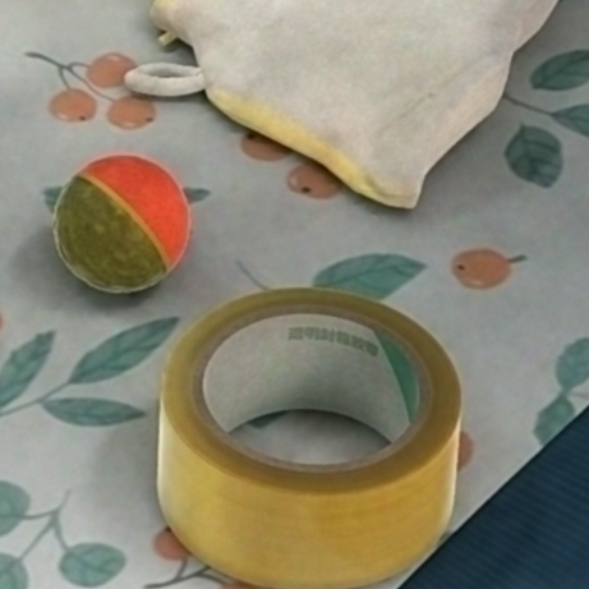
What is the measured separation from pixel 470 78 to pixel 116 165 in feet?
0.473

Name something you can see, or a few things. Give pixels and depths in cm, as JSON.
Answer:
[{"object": "yellow tape roll", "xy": [201, 489], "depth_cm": 139.7}, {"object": "white cloth", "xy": [331, 41], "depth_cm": 158.0}]

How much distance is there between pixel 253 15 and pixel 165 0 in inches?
1.46

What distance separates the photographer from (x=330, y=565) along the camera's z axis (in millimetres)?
1401

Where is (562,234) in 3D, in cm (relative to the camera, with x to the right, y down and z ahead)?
(9.9, -2.2, 154.6)

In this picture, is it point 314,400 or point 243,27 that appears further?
point 243,27

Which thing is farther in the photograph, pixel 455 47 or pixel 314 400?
pixel 455 47

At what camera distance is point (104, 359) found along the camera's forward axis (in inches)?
58.58

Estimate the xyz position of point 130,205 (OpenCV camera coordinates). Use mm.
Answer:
(-58, -32, 1484)

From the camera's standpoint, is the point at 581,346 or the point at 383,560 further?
the point at 581,346

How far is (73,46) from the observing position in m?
1.613

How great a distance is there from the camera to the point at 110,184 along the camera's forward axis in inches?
58.58

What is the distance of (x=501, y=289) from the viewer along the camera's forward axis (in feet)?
4.997

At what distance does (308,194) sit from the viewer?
1557 millimetres

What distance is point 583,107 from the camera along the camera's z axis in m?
1.597

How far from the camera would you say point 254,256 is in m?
1.531

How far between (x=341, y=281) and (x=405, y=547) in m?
0.145

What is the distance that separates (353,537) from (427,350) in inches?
3.00
